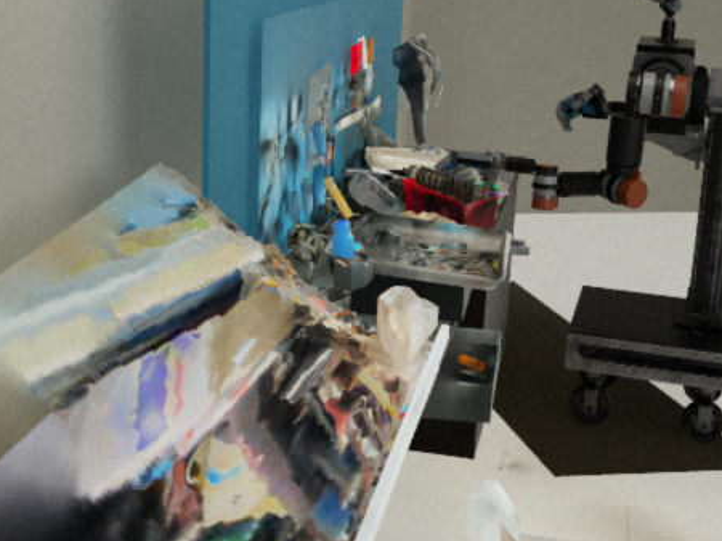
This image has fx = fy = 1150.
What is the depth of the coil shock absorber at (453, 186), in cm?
346.2
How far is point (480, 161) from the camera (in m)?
3.440
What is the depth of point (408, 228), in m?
2.834
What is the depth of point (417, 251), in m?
2.744
